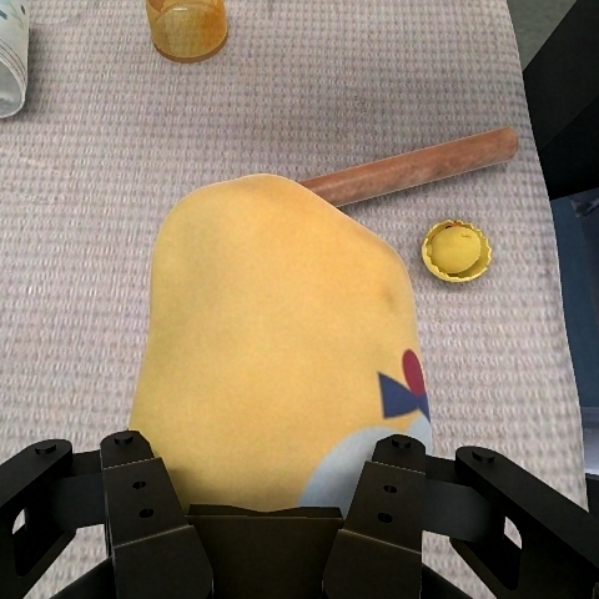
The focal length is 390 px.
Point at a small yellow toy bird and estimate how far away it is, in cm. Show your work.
Position in the image: (444, 253)
Opposite edges: (438, 233), (470, 265)
Apparent size = sqrt((470 - 438)**2 + (265 - 233)**2) = 45 px
Real size ~ 3.1 cm
Depth = focal length * real size / apparent size = 390 * 3.1 / 45 = 26.9 cm
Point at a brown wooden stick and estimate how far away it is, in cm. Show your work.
Position in the image: (507, 140)
Opposite edges: (406, 153), (414, 185)
Apparent size = sqrt((414 - 406)**2 + (185 - 153)**2) = 33 px
Real size ~ 2.5 cm
Depth = focal length * real size / apparent size = 390 * 2.5 / 33 = 29.5 cm
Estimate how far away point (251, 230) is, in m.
0.12
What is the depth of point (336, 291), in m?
0.12
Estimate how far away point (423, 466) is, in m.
0.09
